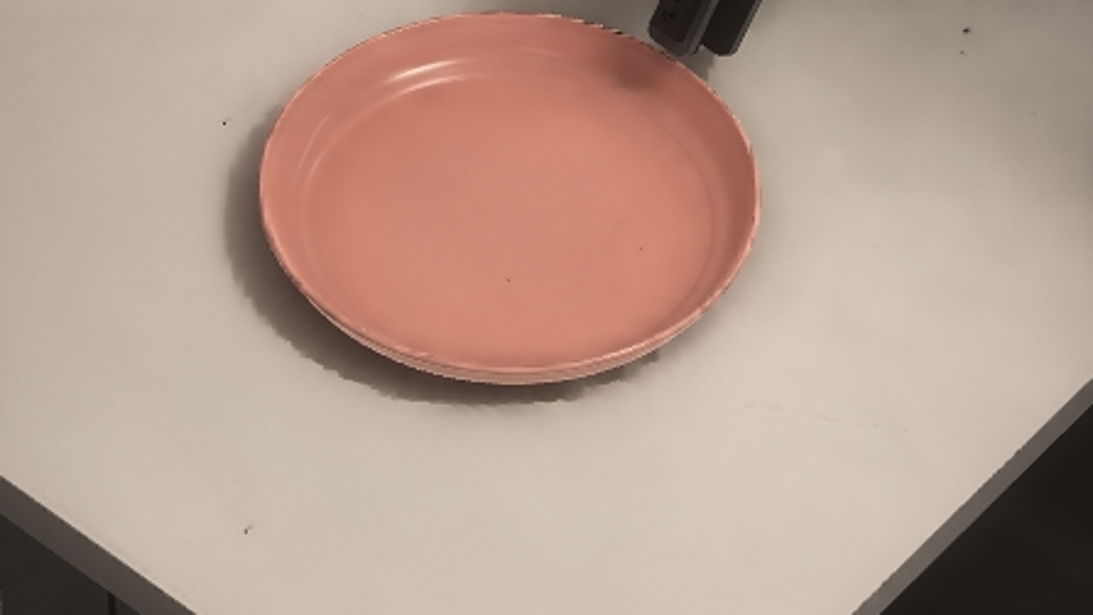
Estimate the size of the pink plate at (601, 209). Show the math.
Physical size ≈ 20.1 cm
Opposite edges: (257, 198), (762, 198)
Apparent size = 762 - 257 = 505 px
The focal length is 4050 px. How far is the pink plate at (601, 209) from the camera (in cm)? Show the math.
Depth = focal length × physical size / apparent size = 4050 × 20.1 / 505 = 161.2 cm
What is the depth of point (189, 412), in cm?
155.8
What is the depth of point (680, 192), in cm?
164.0
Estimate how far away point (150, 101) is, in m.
1.67
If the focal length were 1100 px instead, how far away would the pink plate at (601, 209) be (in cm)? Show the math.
Depth = focal length × physical size / apparent size = 1100 × 20.1 / 505 = 43.8 cm
